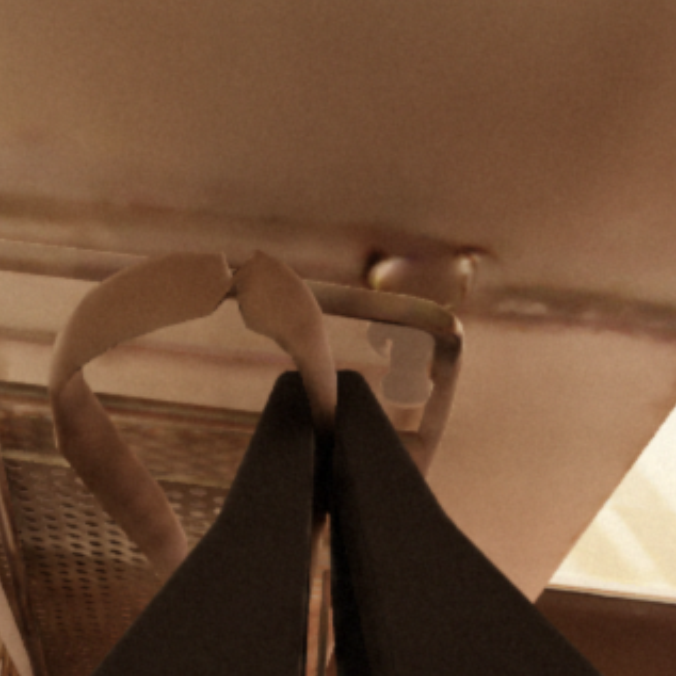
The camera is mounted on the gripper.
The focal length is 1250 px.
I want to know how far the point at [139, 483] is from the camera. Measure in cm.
Its depth is about 14.6 centimetres.
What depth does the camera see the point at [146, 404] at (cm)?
Approximately 18.5 centimetres.
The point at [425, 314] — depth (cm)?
It's roughly 16.1 centimetres from the lens.
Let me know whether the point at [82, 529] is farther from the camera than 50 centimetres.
no
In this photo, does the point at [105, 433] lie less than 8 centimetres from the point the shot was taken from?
no
